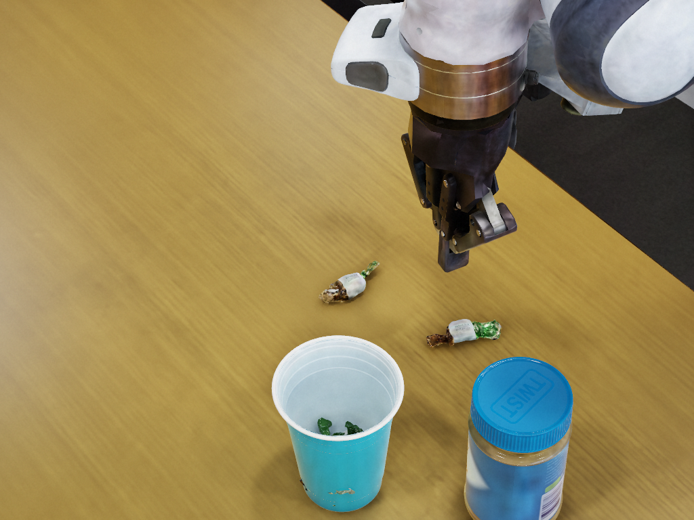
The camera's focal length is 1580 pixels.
Along the optical axis, the point at (629, 208) is offset behind the point at (632, 334) by 1.14 m.
Seen from the camera, the teal cup at (366, 370) lies at a depth of 1.19 m.
The estimated depth of the point at (190, 464) from the camera is 1.25 m.
Along the camera's viewing axis, the point at (434, 296) is 1.36 m out.
The nearer to the camera, of the point at (47, 506) and the point at (615, 57), is the point at (615, 57).
The distance from the camera to the point at (573, 16) is 0.93 m.
